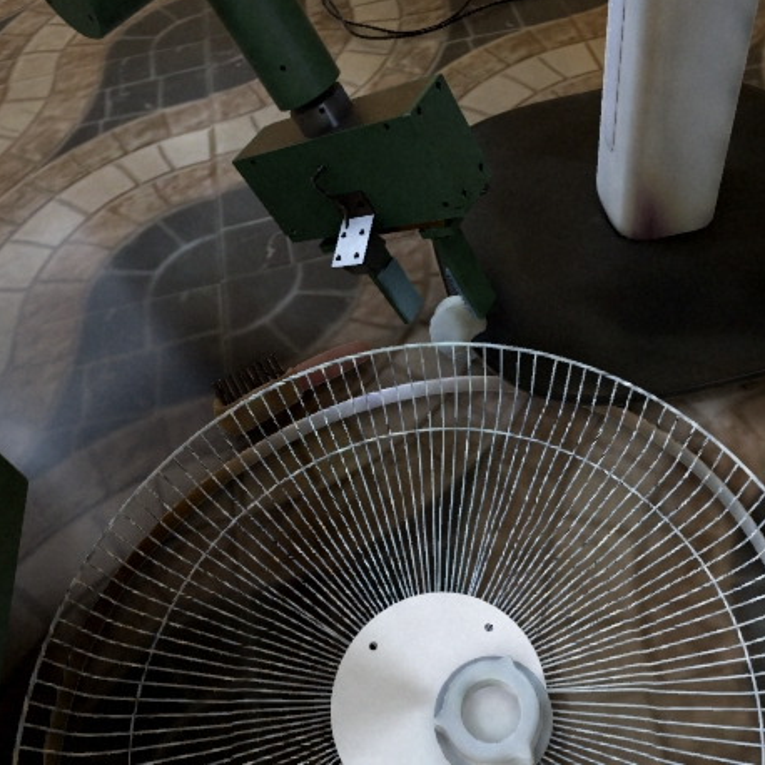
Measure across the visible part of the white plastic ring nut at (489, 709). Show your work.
Actual size ≈ 6.5 cm
Opposite edges: (434, 709), (550, 709)
Apparent size = 550 − 434 = 116 px
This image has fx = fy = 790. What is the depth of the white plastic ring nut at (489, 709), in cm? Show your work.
Depth = focal length × actual size ÷ apparent size = 790 × 6.5 ÷ 116 = 44.3 cm
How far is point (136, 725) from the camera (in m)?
0.462
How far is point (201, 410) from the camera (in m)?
0.596
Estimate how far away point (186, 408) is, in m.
0.599
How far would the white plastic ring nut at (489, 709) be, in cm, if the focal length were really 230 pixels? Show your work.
Depth = focal length × actual size ÷ apparent size = 230 × 6.5 ÷ 116 = 12.9 cm
